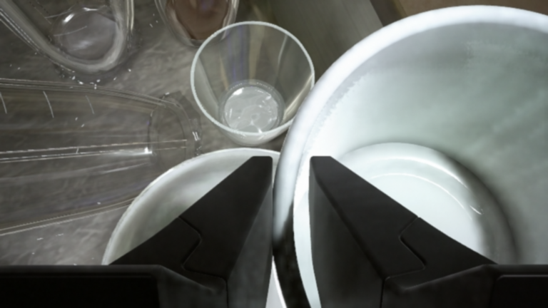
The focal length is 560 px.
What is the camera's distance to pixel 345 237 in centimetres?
7.6

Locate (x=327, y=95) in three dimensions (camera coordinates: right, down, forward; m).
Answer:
(0.010, -0.011, 0.105)

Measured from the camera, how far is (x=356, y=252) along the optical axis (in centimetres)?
7.1

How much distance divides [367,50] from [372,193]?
0.112 ft

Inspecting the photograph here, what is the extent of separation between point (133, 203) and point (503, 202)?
0.210 meters

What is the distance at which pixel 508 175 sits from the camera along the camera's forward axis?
160 millimetres

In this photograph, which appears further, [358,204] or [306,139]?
[306,139]

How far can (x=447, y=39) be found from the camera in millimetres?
118

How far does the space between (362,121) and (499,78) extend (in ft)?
0.115

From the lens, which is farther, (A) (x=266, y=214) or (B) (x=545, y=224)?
(B) (x=545, y=224)

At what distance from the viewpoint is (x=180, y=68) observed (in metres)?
0.420

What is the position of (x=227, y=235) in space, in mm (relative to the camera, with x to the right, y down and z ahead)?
(-6, 10, 71)

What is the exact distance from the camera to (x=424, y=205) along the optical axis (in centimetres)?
16.9

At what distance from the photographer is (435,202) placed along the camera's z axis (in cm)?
16.9

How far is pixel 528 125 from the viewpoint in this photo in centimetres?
14.2

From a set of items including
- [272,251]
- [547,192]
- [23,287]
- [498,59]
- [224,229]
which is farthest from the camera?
[547,192]

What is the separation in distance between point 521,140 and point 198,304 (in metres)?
0.124

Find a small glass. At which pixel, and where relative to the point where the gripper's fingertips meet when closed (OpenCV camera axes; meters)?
(267, 90), offset (-0.007, -0.052, 0.292)
